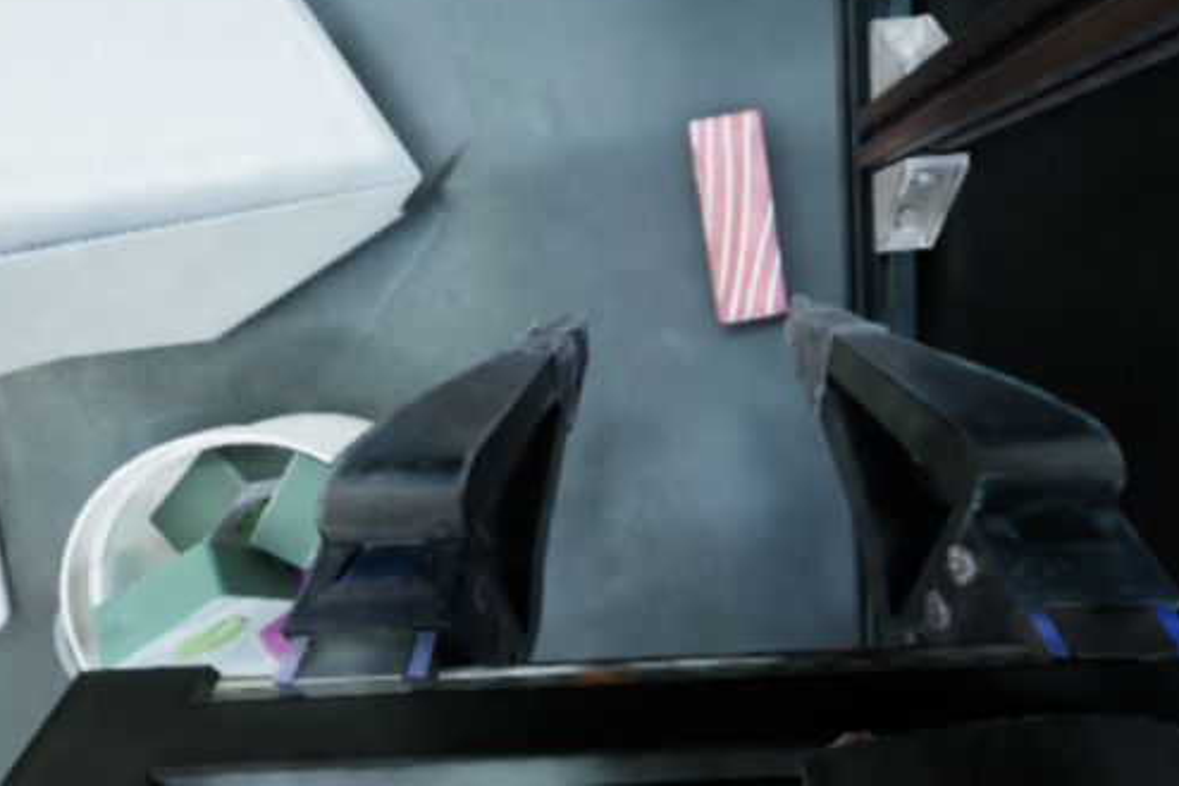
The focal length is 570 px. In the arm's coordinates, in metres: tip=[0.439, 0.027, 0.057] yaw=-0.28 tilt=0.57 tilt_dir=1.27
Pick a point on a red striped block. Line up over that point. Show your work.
Red striped block: at (741, 168)
Going straight down, the gripper lands at: (672, 302)
Error right in the image: about 0.027 m
Error up in the image: about 0.048 m
Image right, in the arm's axes = (cos(yaw), sin(yaw)) = (cos(-0.28), sin(-0.28)) = (0.961, -0.276)
Image up, in the arm's axes = (-sin(yaw), cos(yaw)) = (0.276, 0.961)
Move = error right * image right + error up * image up = 0.027 * (0.961, -0.276) + 0.048 * (0.276, 0.961) = (0.039, 0.039) m
Goal = tip + move = (0.439, 0.027) + (0.039, 0.039) = (0.478, 0.066) m
Length of the move = sqrt(0.039^2 + 0.039^2) = 0.055 m
Lined up already (within 0.02 m)? 0.055 >= 0.02, so no
